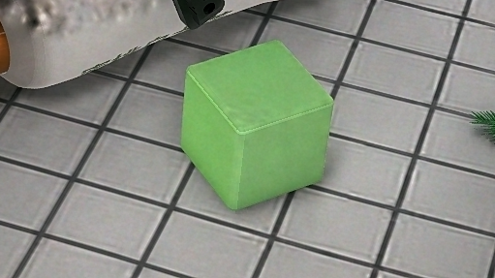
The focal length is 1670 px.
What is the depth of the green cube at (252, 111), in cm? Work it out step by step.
True size ≈ 6.8 cm
Opposite edges: (233, 52), (280, 194)
Apparent size = sqrt((280 - 233)^2 + (194 - 52)^2) = 150 px
Distance = focal length * true size / apparent size = 1670 * 6.8 / 150 = 75.7 cm
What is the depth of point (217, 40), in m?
0.84
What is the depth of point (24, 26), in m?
0.77
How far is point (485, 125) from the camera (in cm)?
80.6
